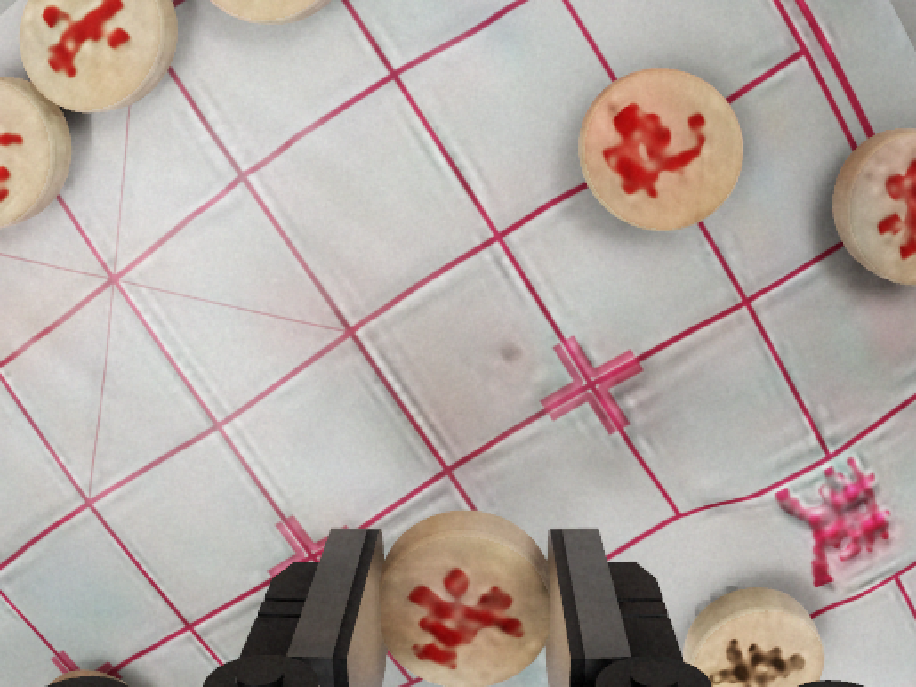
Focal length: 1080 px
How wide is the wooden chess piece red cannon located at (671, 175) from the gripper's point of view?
approx. 25 mm
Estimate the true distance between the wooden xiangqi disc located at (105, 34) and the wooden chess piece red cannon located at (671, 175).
approx. 88 mm
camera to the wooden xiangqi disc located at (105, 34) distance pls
approx. 151 mm
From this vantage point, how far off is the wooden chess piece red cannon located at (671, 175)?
approx. 157 mm
